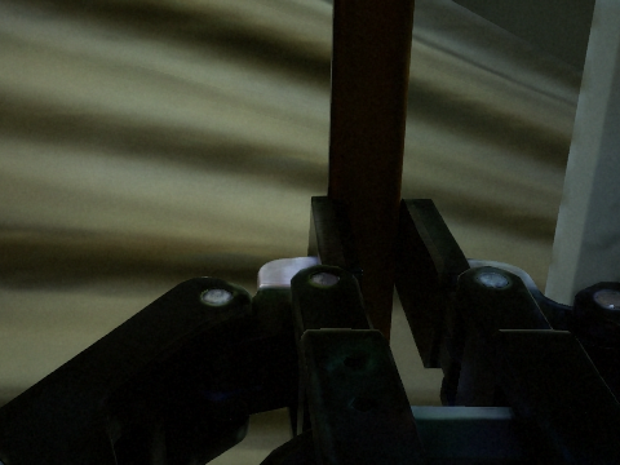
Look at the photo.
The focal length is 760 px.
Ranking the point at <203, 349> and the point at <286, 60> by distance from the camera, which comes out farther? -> the point at <286, 60>
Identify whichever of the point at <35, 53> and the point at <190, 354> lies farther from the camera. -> the point at <35, 53>
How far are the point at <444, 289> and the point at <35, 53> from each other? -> about 15 inches
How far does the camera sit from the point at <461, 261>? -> about 6 inches
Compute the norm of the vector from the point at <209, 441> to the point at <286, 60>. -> about 16 inches
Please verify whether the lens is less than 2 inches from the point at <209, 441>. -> no
